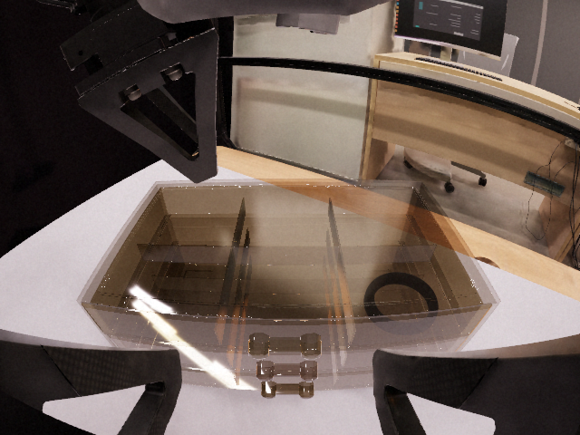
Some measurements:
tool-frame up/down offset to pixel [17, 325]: 0.065 m down
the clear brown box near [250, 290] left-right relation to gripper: left
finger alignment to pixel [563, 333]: 0.295 m to the right, 0.072 m down
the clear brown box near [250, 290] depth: 0.141 m
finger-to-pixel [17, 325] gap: 0.321 m
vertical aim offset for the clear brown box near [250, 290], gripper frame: 0.015 m up
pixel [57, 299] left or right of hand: left
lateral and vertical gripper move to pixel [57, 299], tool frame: 0.250 m to the left, 0.037 m down
